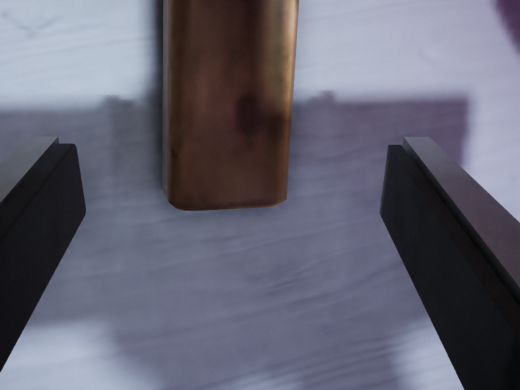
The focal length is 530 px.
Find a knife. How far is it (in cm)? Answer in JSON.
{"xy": [212, 153], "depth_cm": 12.7}
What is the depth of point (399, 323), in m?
0.187
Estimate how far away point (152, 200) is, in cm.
15.0
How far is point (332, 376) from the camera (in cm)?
18.5
